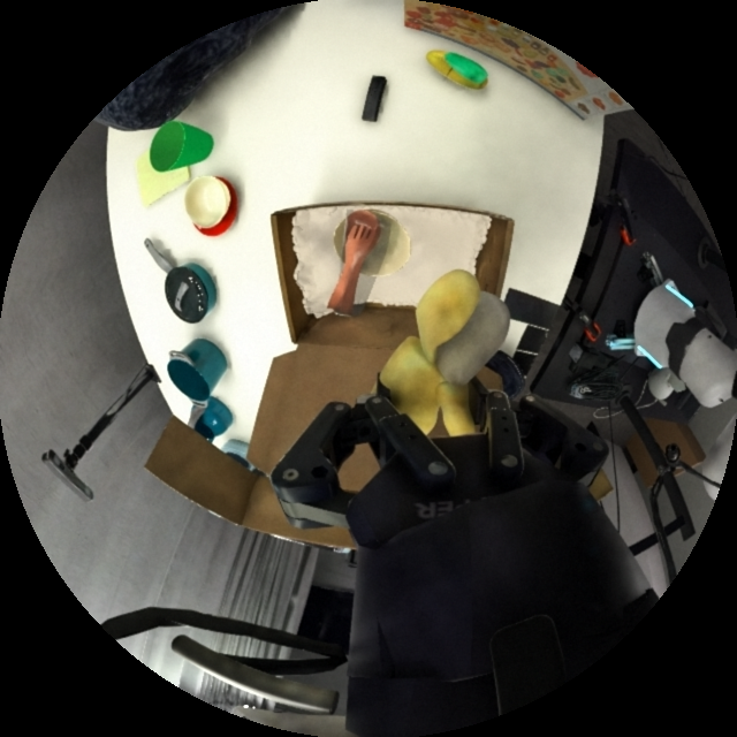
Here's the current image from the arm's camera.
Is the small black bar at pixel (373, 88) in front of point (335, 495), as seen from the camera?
No
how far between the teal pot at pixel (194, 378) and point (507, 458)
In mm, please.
That's roughly 600 millimeters.
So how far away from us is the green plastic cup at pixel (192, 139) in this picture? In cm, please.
17.9 centimeters or so.
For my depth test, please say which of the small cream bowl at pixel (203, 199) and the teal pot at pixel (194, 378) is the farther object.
The teal pot, by depth.
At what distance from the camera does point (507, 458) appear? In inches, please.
The depth is 2.9 inches.
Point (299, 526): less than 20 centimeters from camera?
Yes
